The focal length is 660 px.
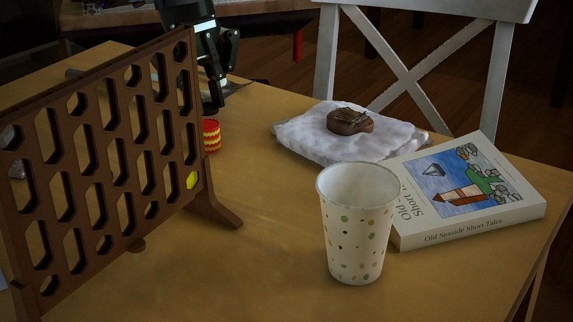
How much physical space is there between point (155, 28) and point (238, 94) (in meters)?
0.523

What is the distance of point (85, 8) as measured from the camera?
149.7 cm

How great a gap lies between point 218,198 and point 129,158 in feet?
0.687

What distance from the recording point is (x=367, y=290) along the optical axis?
703mm

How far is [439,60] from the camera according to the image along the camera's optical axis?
1.261 metres

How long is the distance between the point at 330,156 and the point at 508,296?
0.991 feet

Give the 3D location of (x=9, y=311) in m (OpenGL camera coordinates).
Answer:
(-0.285, -0.155, -0.681)

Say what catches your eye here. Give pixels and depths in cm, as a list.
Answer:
- white chair (488, 124): 123.6 cm
- brown game rack (139, 59): 63.2 cm
- paperback book (443, 207): 78.3 cm
- paper cup (350, 223): 65.6 cm

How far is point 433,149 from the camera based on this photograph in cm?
85.7

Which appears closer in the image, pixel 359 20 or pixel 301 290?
pixel 301 290

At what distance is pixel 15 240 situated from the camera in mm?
562

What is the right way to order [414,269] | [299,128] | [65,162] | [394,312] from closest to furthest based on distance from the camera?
[65,162] < [394,312] < [414,269] < [299,128]

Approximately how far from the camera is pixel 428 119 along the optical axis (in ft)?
4.278

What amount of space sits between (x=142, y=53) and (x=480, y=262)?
42.9 cm

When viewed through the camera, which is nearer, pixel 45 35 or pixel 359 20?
pixel 359 20

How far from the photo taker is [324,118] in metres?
0.984

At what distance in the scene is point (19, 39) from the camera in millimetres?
2330

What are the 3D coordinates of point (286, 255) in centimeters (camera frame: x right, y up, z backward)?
(0.0, -10.7, -75.4)
